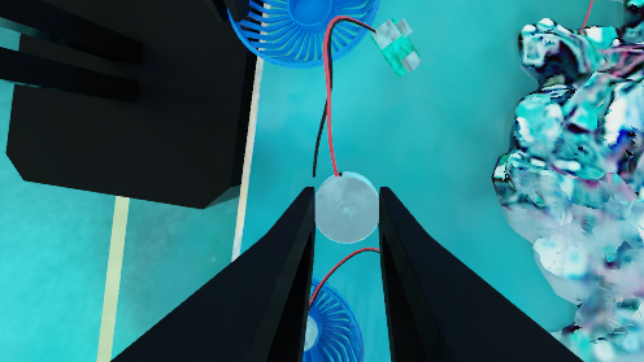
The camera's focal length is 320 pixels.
Q: Find the true width of the silver motor near 338,219.
A: 22mm.
Q: What's the distance to the blue fan grille near 305,20 from the camera position?
A: 205mm.
Q: Estimate the camera's range to the silver motor near 338,219.
A: 111mm.
